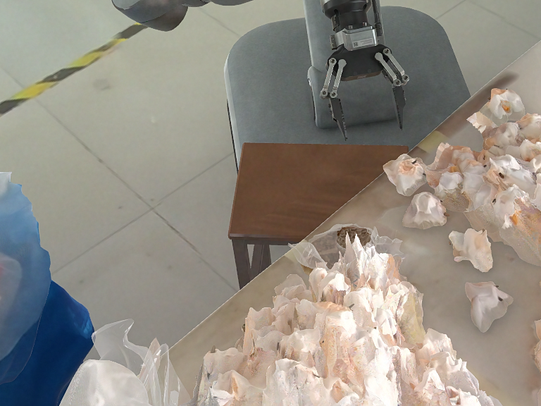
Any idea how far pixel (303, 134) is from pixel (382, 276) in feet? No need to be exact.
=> Around 3 feet
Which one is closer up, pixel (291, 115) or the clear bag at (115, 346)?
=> The clear bag at (115, 346)
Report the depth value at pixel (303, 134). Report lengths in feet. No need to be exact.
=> Around 8 feet
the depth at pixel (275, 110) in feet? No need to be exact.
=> Around 8 feet
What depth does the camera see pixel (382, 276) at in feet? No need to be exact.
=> Around 5 feet
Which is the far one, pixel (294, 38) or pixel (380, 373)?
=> Pixel (294, 38)
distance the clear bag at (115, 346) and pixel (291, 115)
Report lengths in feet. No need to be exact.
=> Around 4 feet
